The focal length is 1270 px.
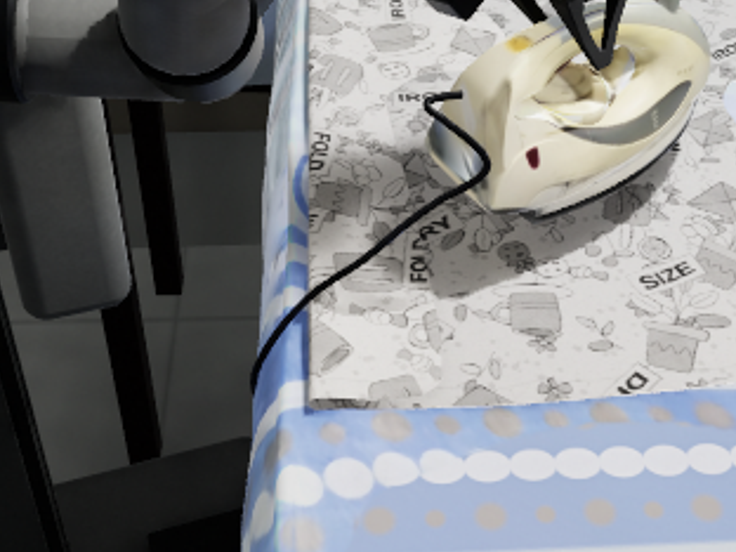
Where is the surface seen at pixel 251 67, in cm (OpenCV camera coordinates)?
(-7.7, -13.9, 84.9)

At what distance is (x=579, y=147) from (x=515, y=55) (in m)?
0.096

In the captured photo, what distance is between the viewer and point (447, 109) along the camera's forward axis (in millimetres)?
918

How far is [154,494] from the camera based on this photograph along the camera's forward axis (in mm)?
1784

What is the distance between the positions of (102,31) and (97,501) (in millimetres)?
1062

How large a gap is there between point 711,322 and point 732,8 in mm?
443

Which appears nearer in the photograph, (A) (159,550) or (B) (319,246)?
(B) (319,246)

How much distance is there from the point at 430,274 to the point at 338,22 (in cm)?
33.3

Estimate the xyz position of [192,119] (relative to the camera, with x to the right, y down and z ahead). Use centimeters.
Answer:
(-29.5, -26.6, 217.5)

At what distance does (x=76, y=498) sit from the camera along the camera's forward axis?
1.780m

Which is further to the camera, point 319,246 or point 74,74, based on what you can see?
point 319,246

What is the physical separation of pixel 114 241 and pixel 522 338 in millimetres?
385

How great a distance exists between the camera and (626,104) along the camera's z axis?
3.130 ft

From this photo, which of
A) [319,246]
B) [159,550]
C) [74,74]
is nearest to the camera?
[74,74]

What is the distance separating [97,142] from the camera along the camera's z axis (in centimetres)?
104.0

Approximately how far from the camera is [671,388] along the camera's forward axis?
90.3 centimetres

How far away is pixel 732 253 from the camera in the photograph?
99.9cm

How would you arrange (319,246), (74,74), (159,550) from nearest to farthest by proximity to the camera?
(74,74) < (319,246) < (159,550)

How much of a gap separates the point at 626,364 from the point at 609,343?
2.3cm

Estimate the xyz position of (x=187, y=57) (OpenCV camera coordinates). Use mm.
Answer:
(-107, -130, 764)

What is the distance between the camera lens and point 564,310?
0.956 metres

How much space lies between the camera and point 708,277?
3.217ft
